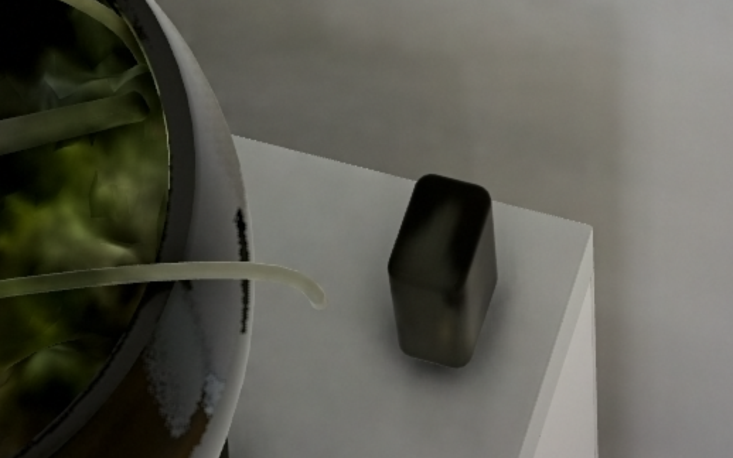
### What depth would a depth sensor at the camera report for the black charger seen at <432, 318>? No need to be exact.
~113 cm

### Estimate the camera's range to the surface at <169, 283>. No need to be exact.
~93 cm

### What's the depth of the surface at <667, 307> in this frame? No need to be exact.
~143 cm

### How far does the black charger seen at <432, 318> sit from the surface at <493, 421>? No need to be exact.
~5 cm

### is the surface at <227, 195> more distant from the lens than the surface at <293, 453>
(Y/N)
N

